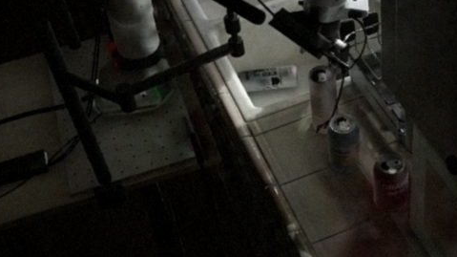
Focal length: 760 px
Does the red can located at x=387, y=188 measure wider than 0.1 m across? no
